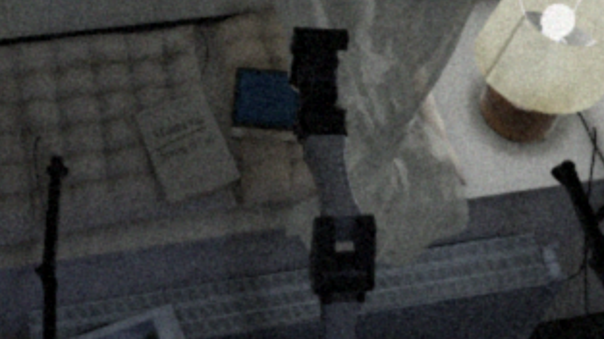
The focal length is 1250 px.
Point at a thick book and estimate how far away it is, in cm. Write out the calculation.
Location: (190, 122)
Edges: (152, 163), (221, 136)
Size in the image = sqrt((221 - 152)^2 + (163 - 136)^2) = 74 px
True size ≈ 13.7 cm
Depth = focal length * true size / size in the image = 1250 * 13.7 / 74 = 231.4 cm
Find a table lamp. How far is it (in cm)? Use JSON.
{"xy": [523, 91], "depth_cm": 229.4}
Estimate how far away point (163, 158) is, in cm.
229.4
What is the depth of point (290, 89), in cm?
238.8
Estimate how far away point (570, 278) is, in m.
2.839
